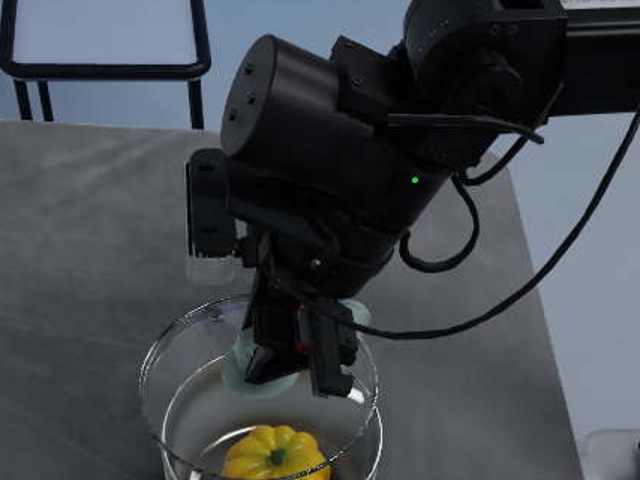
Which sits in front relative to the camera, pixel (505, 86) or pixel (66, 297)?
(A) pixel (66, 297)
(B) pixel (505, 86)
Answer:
(B) pixel (505, 86)
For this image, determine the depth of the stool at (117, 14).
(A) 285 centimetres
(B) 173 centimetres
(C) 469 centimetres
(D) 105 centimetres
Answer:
(B) 173 centimetres
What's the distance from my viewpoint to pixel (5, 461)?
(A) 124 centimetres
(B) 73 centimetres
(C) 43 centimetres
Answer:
(B) 73 centimetres
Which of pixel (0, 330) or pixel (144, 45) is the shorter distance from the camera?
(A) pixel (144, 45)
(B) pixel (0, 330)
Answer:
(B) pixel (0, 330)
